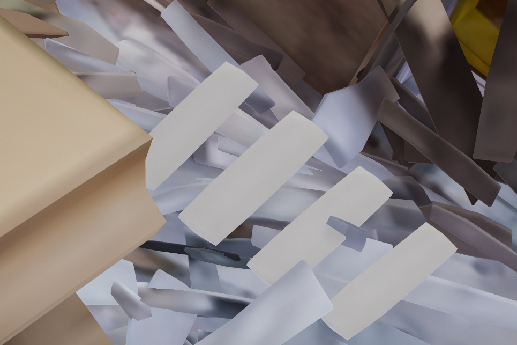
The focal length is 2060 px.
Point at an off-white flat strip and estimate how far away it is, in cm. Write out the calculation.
Pixel: (173, 147)
Edges: (174, 107), (206, 139)
Span in the image = √((206 - 174)² + (139 - 107)²) = 45 px
Physical span ≈ 1.6 cm
Depth = focal length · physical span / span in the image = 2060 · 1.6 / 45 = 73.2 cm
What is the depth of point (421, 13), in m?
0.783
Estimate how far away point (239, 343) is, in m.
0.651
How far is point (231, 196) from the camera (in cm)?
71.2
